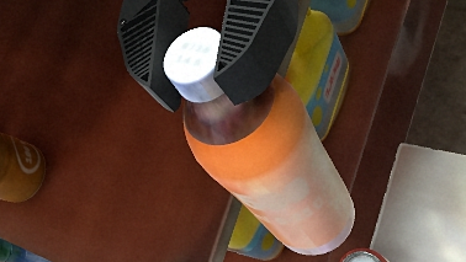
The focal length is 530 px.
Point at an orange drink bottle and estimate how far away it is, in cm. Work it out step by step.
Position in the image: (307, 204)
Edge pixels: (227, 190), (321, 142)
Span in pixels = √((321 − 227)² + (190 − 142)²) = 106 px
True span ≈ 6.1 cm
Distance from the camera = focal length × true span ÷ span in pixels = 530 × 6.1 ÷ 106 = 30.5 cm
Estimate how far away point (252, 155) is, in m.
0.256
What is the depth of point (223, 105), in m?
0.242
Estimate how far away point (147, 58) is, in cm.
23.4
